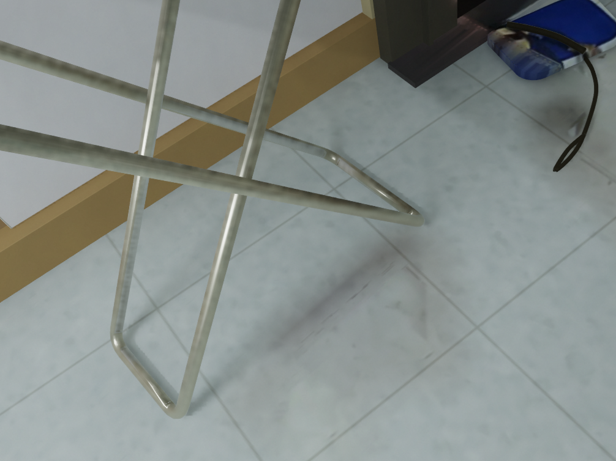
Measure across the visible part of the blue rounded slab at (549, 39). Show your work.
Physical size ≈ 24.3 cm
Endpoints: (502, 60), (610, 13)
Apparent size = √((610 - 502)² + (60 - 13)²) = 118 px
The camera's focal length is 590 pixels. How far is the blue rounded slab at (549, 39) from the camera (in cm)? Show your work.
Depth = focal length · physical size / apparent size = 590 · 24.3 / 118 = 121.5 cm
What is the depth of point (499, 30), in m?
1.195
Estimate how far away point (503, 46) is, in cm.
117.0
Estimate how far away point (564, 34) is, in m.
1.166
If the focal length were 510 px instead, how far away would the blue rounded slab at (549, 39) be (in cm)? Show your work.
Depth = focal length · physical size / apparent size = 510 · 24.3 / 118 = 105.0 cm
